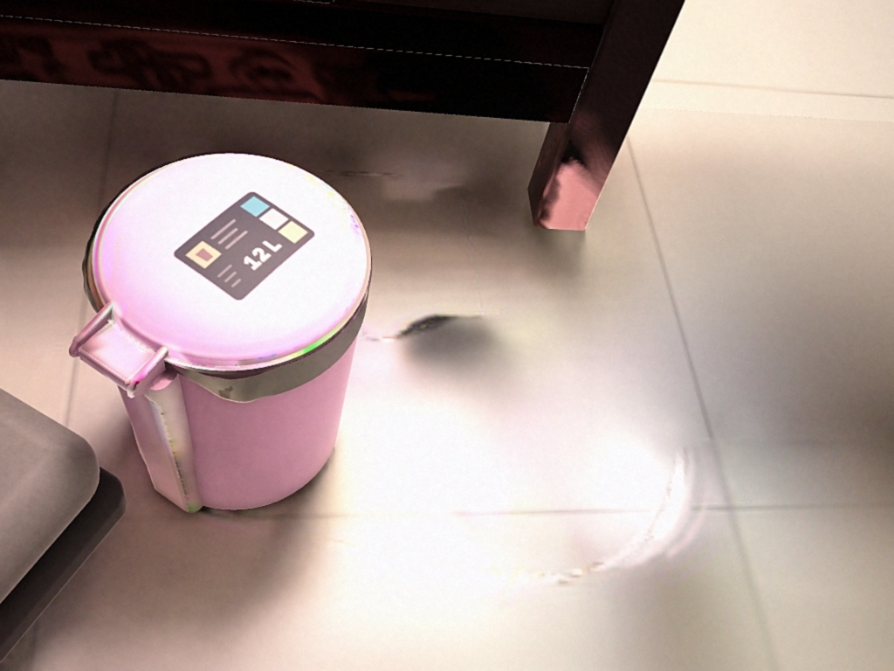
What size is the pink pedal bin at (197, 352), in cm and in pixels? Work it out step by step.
Real size ≈ 38.1 cm
Edge pixels: (174, 503), (254, 153)
Size in pixels = √((254 - 174)² + (503 - 153)²) = 359 px
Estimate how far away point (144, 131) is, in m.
1.34
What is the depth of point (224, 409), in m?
0.85
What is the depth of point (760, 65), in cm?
168.6
